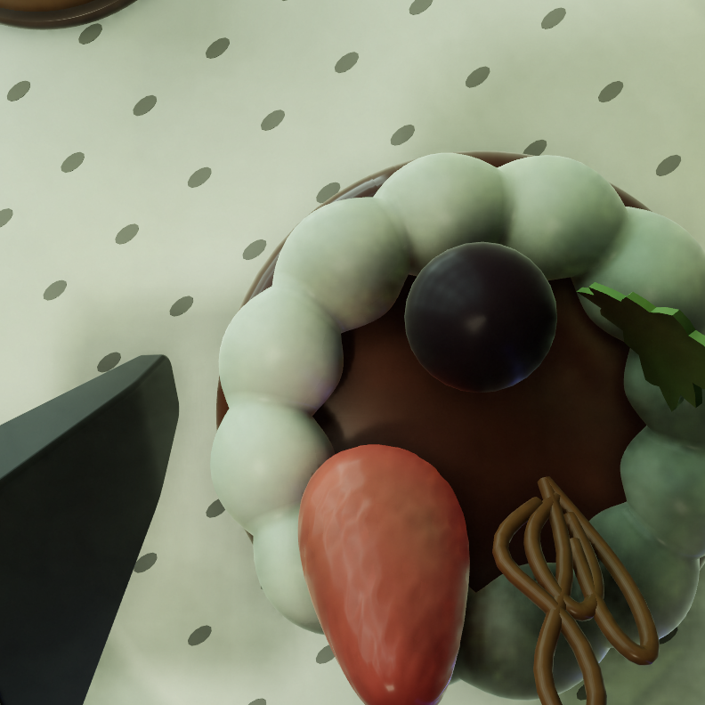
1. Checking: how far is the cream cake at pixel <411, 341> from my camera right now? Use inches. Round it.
About 3 inches
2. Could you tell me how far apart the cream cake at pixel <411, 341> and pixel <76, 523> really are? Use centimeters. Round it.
About 4 centimeters
